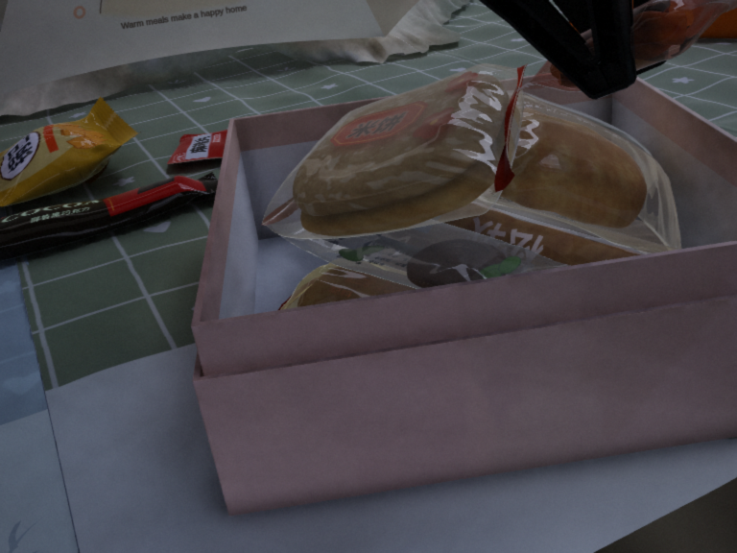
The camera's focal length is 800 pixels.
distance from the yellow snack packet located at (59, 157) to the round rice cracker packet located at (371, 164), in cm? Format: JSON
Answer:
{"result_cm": 29.3}
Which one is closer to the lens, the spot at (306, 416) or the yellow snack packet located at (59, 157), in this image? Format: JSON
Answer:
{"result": "spot at (306, 416)"}
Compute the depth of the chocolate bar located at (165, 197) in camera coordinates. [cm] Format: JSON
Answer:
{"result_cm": 45.1}
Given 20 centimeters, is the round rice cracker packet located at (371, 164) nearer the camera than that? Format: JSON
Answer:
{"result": false}
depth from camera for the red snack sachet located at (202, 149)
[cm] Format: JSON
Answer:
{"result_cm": 53.8}
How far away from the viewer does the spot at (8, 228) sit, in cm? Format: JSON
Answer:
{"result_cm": 43.1}
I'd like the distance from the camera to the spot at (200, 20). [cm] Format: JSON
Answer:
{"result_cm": 72.4}
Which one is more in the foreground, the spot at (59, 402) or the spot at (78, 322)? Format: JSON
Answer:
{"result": "spot at (59, 402)"}
